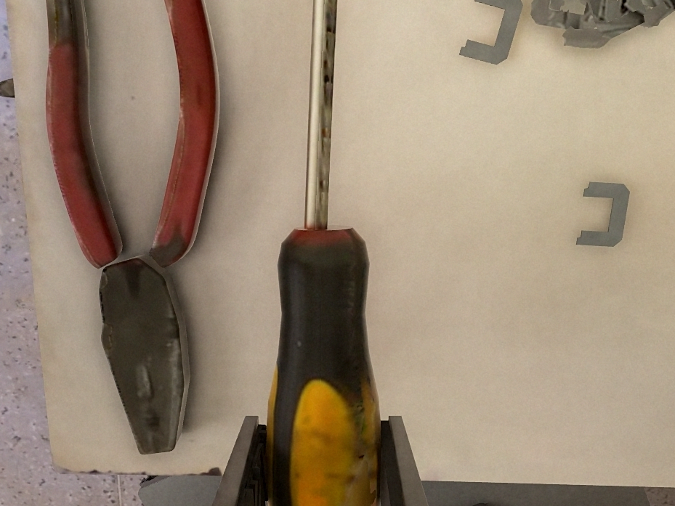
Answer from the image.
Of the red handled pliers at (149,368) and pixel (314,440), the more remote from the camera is the red handled pliers at (149,368).
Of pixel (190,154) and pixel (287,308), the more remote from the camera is pixel (190,154).
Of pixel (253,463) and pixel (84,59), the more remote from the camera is pixel (84,59).
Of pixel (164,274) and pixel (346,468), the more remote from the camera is pixel (164,274).
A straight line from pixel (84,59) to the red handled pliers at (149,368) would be 121 millimetres long.
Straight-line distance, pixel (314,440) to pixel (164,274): 102 millimetres.
